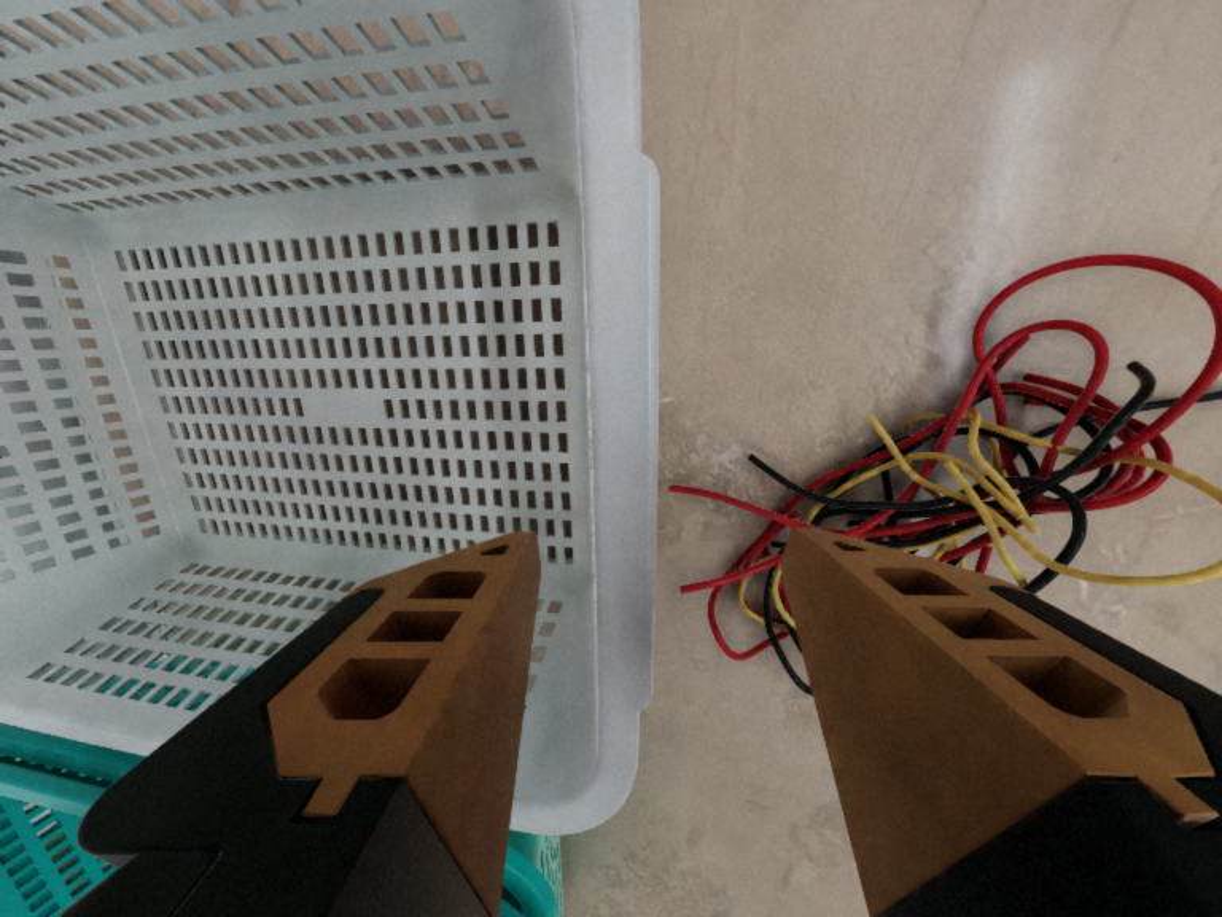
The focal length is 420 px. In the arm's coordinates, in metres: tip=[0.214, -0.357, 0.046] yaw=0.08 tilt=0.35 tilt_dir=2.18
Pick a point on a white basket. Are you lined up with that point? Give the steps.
White basket: pixel (608, 273)
Where the gripper would land: (678, 439)
Offset right in the picture: about -0.014 m
Offset up in the picture: about 0.063 m
Picture right, in the arm's axes = (cos(yaw), sin(yaw)) = (cos(0.08), sin(0.08)) = (0.997, 0.080)
Picture up, in the arm's axes = (-sin(yaw), cos(yaw)) = (-0.080, 0.997)
Move = offset right * picture right + offset up * picture up = -0.014 * (0.997, 0.080) + 0.063 * (-0.080, 0.997) = (-0.019, 0.062) m
Target = tip + move = (0.214, -0.357) + (-0.019, 0.062) = (0.195, -0.295) m
Length of the move = sqrt((-0.019)^2 + 0.062^2) = 0.065 m
Lined up (within 0.02 m)? 0.065 >= 0.02, so no
